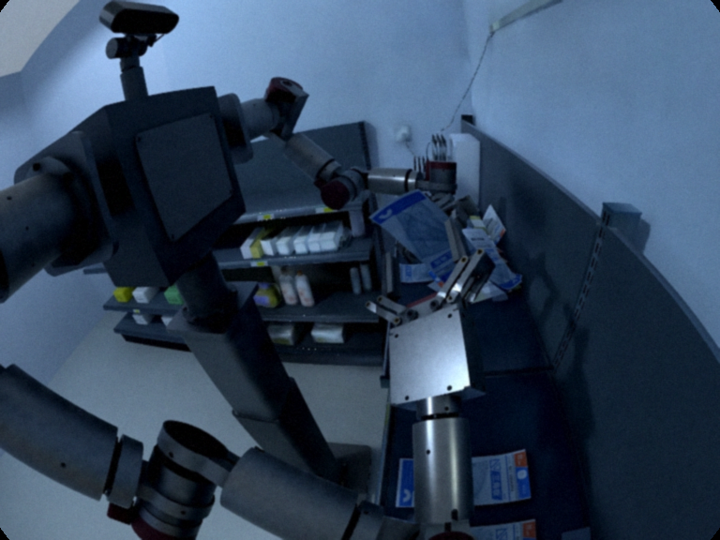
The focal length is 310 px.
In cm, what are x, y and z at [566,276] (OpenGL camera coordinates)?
(34.0, -1.0, -42.3)

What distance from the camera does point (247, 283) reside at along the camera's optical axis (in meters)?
0.650

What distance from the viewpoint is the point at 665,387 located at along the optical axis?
17.5cm

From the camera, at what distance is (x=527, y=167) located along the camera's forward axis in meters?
0.559

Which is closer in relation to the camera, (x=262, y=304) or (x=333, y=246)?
(x=333, y=246)

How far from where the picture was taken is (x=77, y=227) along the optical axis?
244 millimetres

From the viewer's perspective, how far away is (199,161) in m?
0.447

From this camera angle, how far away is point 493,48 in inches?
31.23

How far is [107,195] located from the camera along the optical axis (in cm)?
30.4

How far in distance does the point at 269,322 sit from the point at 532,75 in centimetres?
183.7

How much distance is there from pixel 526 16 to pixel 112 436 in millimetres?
1055

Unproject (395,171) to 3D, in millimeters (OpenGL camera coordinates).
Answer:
(89, 249, -739)

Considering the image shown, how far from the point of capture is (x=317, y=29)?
114.9 cm

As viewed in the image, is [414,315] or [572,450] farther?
[572,450]

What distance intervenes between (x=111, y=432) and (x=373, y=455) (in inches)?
55.21

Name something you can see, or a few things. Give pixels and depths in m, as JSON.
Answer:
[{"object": "white bottle", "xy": [304, 282], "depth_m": 1.622}, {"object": "white carton", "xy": [328, 237], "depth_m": 1.402}]

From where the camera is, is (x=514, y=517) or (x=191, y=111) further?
(x=191, y=111)

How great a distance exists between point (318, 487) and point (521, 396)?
386mm
